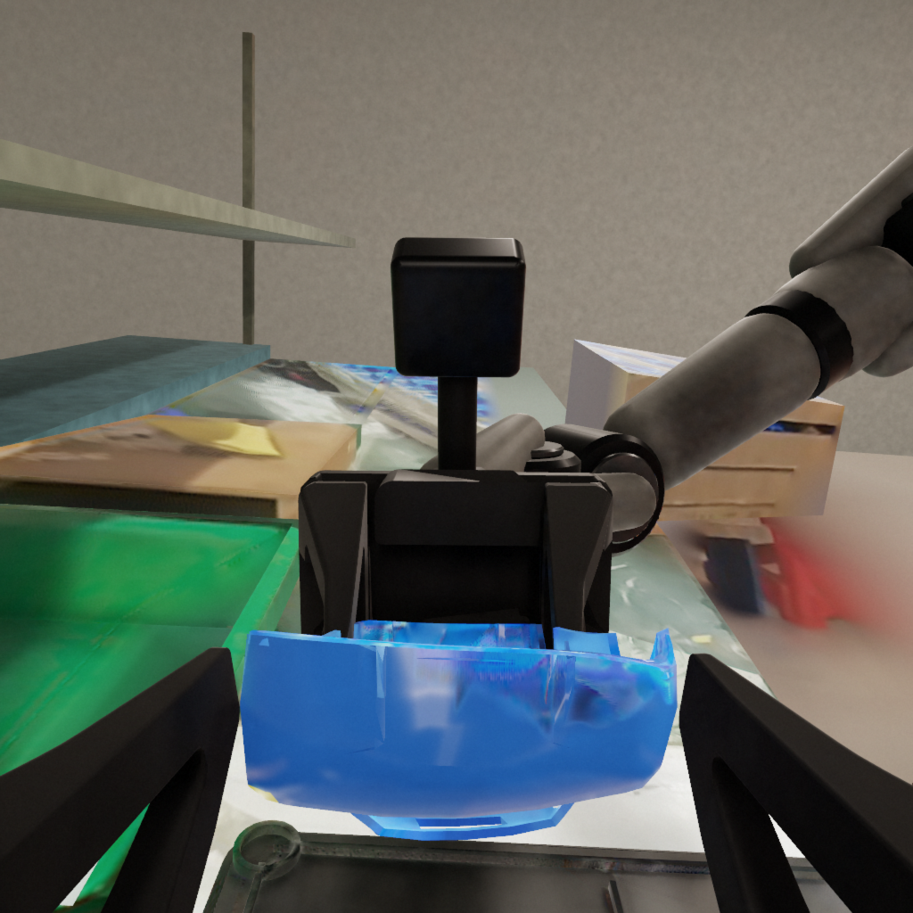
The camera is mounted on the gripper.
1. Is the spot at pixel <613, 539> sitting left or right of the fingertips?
right
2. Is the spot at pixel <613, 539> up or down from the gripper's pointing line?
down
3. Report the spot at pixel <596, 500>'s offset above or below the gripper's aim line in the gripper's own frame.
down by 2.2 cm
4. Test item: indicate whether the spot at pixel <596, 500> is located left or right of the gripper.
right
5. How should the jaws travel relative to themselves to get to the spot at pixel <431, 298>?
left by 1.0 cm, up by 2.6 cm, forward by 14.0 cm
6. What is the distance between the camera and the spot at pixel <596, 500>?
21.2 cm
